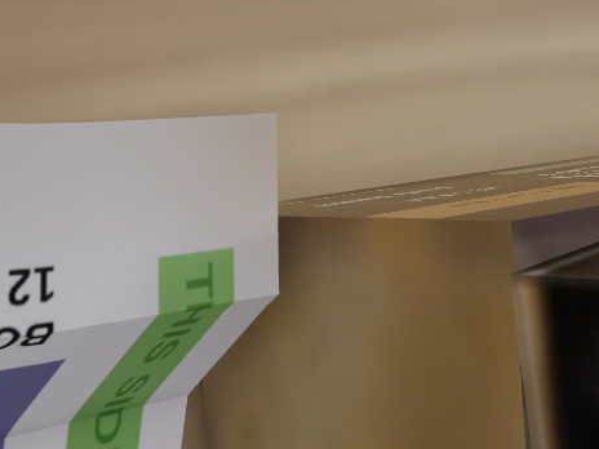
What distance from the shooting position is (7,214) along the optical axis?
22.7 centimetres

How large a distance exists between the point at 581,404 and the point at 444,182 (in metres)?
0.118

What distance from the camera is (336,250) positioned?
275 mm

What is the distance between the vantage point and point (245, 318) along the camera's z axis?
0.895 feet

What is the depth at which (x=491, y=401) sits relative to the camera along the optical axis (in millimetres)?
249

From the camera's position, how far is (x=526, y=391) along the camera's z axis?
9.61 inches

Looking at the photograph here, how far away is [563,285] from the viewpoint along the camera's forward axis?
0.233m

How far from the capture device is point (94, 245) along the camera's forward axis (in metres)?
0.240

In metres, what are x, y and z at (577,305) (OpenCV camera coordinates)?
(0.046, 0.013, 0.232)

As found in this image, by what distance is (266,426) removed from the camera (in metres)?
0.297

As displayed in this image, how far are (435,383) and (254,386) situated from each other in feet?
0.174

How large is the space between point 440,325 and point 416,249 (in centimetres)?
1.5

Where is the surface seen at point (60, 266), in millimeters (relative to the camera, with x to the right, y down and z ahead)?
(-41, 7, 234)

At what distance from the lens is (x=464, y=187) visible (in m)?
0.325

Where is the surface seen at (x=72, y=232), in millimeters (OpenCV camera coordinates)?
(-39, 1, 236)

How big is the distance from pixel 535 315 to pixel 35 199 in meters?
0.087

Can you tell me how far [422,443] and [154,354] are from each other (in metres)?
0.054
